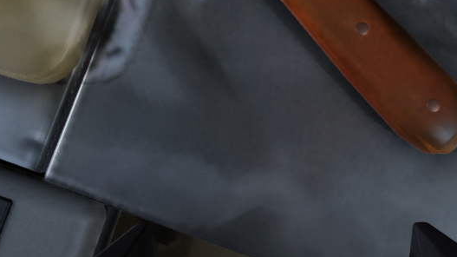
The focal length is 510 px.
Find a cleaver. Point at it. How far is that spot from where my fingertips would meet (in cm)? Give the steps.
Where the fingertips would meet: at (280, 245), depth ≈ 11.3 cm
Cleaver: at (372, 35), depth ≈ 20.4 cm
Ahead = object depth - fingertip depth = 20.4 - 11.3 = 9.1 cm
Right of the fingertips ≈ 4.1 cm
Down from the fingertips ≈ -5.0 cm
Distance = sqrt(ahead^2 + right^2 + down^2) = sqrt(9.1^2 + 4.1^2 + (-5.0)^2) = 11.2 cm
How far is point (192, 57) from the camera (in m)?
0.224
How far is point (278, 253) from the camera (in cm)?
21.2
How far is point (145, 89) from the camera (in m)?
0.221
